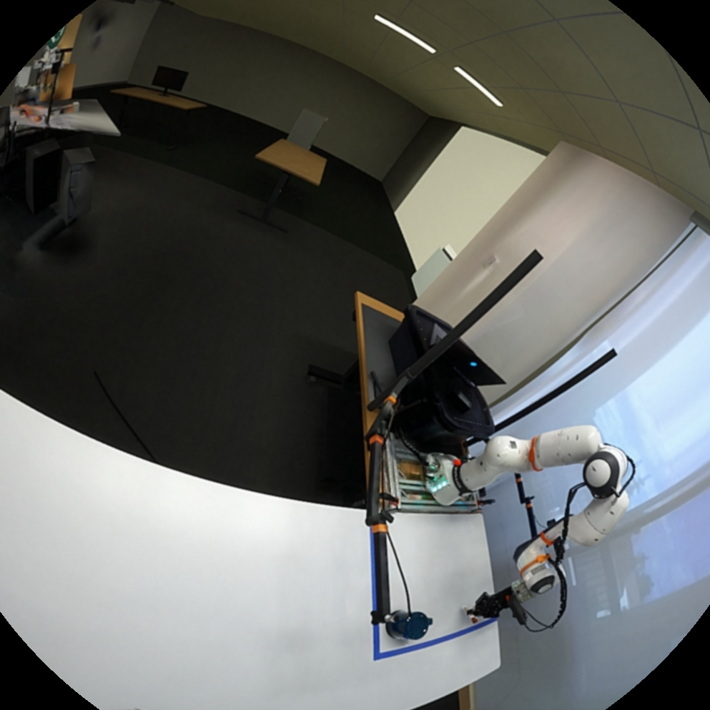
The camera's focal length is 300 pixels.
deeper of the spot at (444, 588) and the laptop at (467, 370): the laptop at (467, 370)
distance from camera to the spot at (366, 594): 704 millimeters
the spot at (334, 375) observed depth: 2094 millimeters
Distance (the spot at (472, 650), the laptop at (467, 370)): 1199 millimeters
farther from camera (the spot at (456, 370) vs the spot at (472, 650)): the spot at (456, 370)
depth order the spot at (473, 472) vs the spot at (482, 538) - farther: the spot at (482, 538)
